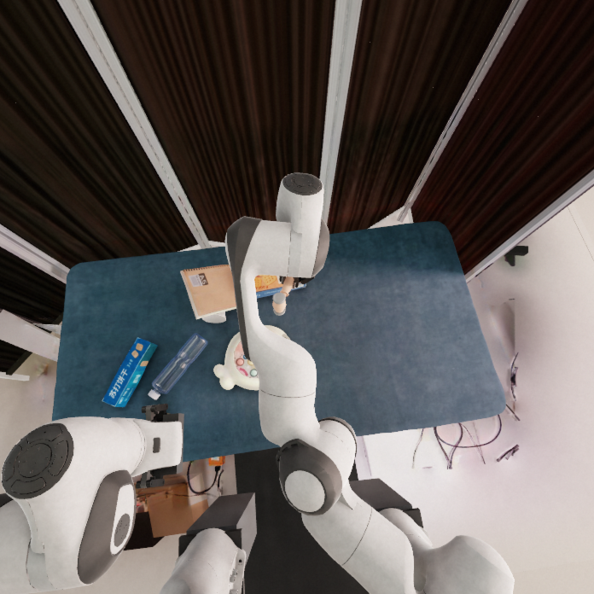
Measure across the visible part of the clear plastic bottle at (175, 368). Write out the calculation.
True size ≈ 21.1 cm
Edge pixels: (156, 392), (201, 337)
Size in the image = sqrt((201 - 156)^2 + (392 - 337)^2) = 71 px
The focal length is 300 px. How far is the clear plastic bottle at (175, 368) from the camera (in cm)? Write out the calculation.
Depth = focal length * true size / size in the image = 300 * 21.1 / 71 = 89.2 cm
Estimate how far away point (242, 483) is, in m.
1.363
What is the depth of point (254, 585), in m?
1.250
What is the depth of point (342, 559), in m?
0.503
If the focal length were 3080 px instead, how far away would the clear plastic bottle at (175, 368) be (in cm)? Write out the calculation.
Depth = focal length * true size / size in the image = 3080 * 21.1 / 71 = 915.3 cm
